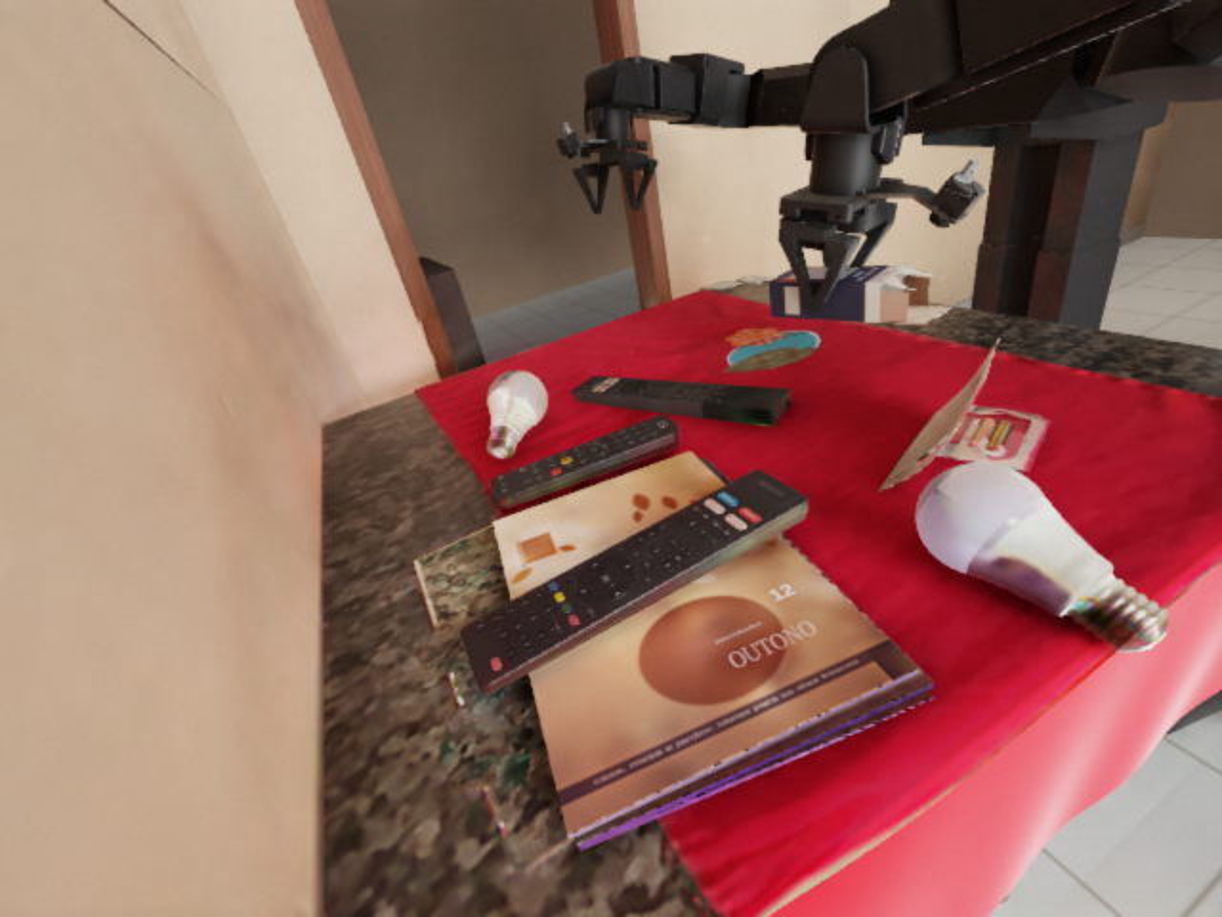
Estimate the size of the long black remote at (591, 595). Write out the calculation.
True size: about 21.0 cm
Endpoints: (469, 664), (788, 487)
Size in the image = sqrt((788 - 469)^2 + (664 - 487)^2) = 365 px
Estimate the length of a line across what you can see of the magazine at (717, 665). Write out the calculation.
True size: about 16.4 cm
Endpoints: (546, 748), (851, 602)
Size in the image = sqrt((851 - 546)^2 + (748 - 602)^2) = 338 px
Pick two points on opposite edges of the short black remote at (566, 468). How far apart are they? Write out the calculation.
True size: about 16.4 cm
Endpoints: (492, 495), (679, 427)
Size in the image = sqrt((679 - 492)^2 + (495 - 427)^2) = 199 px
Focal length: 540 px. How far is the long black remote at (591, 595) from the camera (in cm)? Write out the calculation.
Depth = focal length * true size / size in the image = 540 * 21.0 / 365 = 31.1 cm
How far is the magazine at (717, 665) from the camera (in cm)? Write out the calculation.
Depth = focal length * true size / size in the image = 540 * 16.4 / 338 = 26.2 cm
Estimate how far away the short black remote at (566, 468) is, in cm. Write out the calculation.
Depth = focal length * true size / size in the image = 540 * 16.4 / 199 = 44.5 cm
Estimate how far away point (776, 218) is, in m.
1.822
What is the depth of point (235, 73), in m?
1.113
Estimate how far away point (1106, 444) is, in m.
0.356
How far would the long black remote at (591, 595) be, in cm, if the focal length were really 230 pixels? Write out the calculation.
Depth = focal length * true size / size in the image = 230 * 21.0 / 365 = 13.2 cm
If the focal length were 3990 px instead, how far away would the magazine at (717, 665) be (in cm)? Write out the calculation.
Depth = focal length * true size / size in the image = 3990 * 16.4 / 338 = 193.6 cm
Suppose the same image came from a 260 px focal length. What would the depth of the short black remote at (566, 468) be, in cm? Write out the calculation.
Depth = focal length * true size / size in the image = 260 * 16.4 / 199 = 21.4 cm
